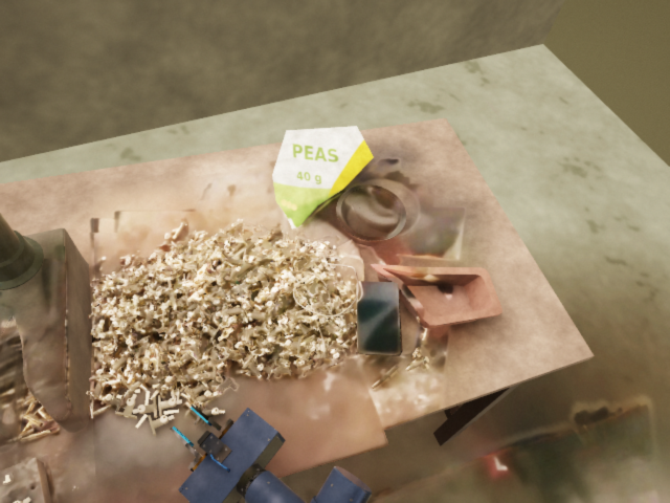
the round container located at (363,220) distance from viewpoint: 123 centimeters
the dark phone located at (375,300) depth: 105 centimeters
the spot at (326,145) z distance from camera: 127 centimeters
